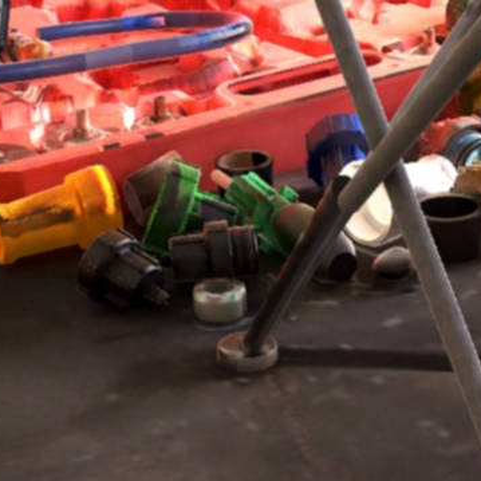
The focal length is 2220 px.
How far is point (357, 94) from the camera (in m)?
1.038
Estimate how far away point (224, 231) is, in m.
1.338
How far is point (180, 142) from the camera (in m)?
1.479
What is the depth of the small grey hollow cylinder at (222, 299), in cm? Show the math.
Physical size: about 3.1 cm
Opposite edges: (193, 299), (246, 299)
Apparent size = 246 - 193 = 53 px
Distance = focal length * physical size / apparent size = 2220 * 3.1 / 53 = 129.8 cm
